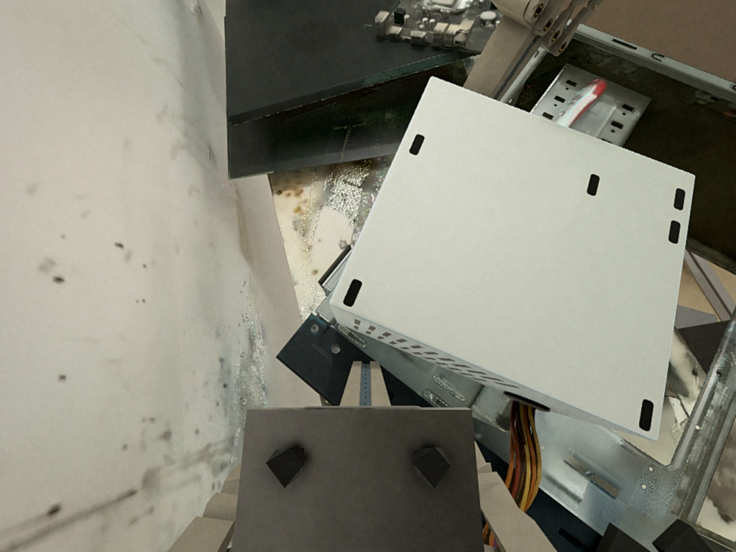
[INFO] shallower of the spot at column 333, row 398 and the spot at column 625, row 300: the spot at column 625, row 300
[INFO] d(the spot at column 564, row 235, the spot at column 730, row 179): 13.5 in
[INFO] the spot at column 564, row 235 compared to the spot at column 277, row 159, nearer: the spot at column 564, row 235
[INFO] depth of the spot at column 610, row 133: 11.7 in
